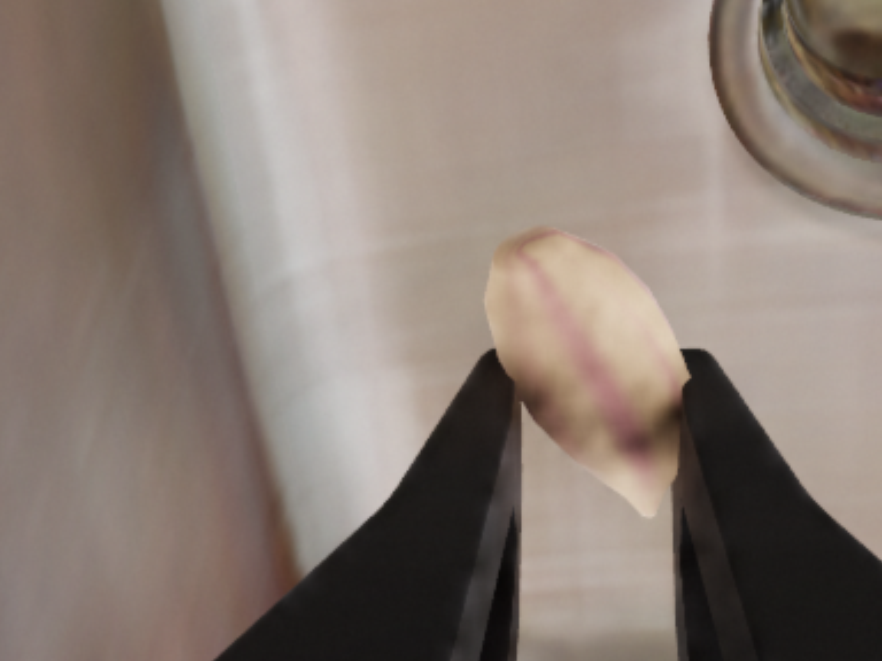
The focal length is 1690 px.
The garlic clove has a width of 0.6 inches.
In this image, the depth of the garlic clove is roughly 5.5 inches.
